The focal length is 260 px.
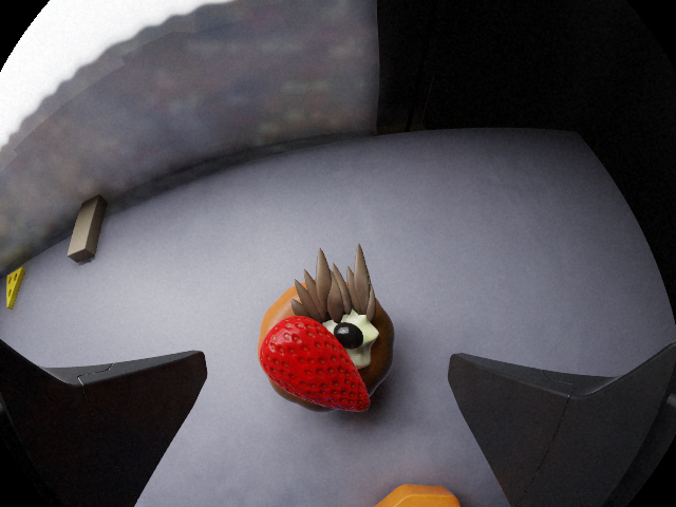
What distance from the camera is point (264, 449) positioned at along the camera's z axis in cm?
10.7

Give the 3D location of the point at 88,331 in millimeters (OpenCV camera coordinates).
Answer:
(-186, 58, 128)

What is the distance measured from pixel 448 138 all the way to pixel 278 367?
22.8 cm

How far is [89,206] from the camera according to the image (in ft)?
0.531

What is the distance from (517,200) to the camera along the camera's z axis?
180 millimetres

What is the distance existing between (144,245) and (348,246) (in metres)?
0.150

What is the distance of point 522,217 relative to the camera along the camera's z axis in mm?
173

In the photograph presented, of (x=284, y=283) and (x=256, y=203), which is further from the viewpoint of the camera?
(x=256, y=203)

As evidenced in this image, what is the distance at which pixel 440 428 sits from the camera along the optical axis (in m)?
0.112

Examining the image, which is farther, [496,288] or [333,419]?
[496,288]

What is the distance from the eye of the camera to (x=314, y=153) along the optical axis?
0.644 feet

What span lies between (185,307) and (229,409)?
0.217ft

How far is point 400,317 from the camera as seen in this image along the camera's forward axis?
141mm

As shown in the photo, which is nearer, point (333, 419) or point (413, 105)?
point (333, 419)

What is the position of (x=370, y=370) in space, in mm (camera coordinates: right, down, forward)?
(12, 42, 88)

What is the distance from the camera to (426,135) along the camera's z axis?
210 millimetres

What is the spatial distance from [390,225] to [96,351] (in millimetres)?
227
